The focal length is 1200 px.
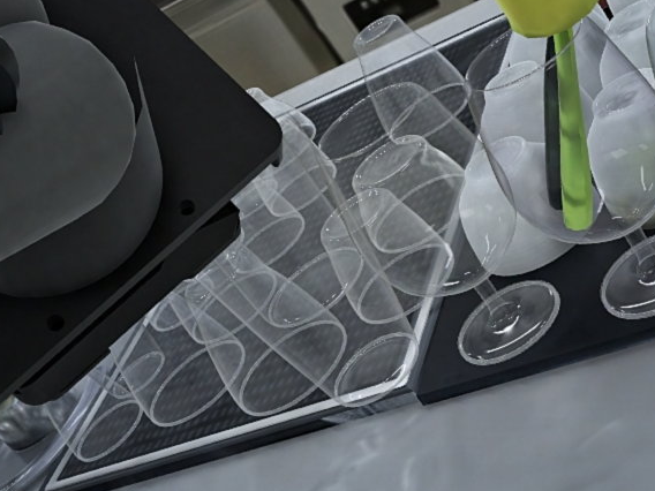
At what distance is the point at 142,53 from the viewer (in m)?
0.300

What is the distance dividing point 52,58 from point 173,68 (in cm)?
8.1

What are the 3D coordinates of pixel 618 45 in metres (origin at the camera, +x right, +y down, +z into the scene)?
(0.164, -0.113, 0.664)

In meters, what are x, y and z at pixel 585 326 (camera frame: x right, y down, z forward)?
(0.127, 0.040, 0.582)

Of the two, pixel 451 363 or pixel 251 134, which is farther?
pixel 451 363

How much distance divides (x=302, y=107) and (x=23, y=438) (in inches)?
15.23

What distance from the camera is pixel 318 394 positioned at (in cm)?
68.4

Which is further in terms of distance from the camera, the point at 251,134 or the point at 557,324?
the point at 557,324

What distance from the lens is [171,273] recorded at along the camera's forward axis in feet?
1.002

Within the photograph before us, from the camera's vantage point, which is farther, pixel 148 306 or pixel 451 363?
pixel 451 363

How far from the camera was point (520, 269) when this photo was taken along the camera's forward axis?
0.651 m

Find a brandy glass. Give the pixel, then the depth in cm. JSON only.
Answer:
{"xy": [391, 152], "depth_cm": 54.2}

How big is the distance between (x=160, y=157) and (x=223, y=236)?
3.1 centimetres

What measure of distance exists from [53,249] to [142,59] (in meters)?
0.067

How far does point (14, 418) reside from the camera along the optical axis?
86.8 centimetres

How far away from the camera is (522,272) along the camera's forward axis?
652mm

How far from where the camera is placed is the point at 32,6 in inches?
9.27

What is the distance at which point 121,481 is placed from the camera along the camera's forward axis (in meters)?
0.750
